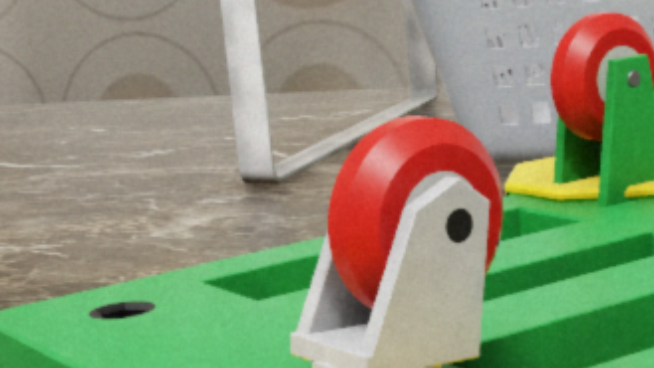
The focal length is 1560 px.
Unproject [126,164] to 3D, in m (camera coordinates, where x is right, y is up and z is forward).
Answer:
(-0.080, 0.008, 0.620)

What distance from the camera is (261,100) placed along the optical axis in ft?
1.751

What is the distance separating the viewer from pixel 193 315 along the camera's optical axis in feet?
0.966

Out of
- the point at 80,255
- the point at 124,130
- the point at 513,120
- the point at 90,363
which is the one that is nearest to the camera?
the point at 90,363

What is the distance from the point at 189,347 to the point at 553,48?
24.0 cm

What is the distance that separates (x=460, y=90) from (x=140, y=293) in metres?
0.210

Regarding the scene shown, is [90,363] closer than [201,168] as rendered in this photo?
Yes

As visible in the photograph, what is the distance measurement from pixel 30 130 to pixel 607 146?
448 mm

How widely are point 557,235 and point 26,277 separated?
0.556 ft

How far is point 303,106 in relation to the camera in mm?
752

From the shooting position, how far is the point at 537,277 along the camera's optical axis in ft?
1.024

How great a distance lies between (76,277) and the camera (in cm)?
43.0

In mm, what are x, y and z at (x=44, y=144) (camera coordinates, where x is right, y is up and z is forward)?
(-126, 18, 698)

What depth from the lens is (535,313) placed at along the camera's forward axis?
0.273 metres

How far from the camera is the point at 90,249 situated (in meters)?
0.464

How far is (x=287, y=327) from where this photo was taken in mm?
280

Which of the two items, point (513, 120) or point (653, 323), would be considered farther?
point (513, 120)

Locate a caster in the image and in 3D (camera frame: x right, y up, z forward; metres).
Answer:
[402,253], at (0.011, -0.010, 0.218)
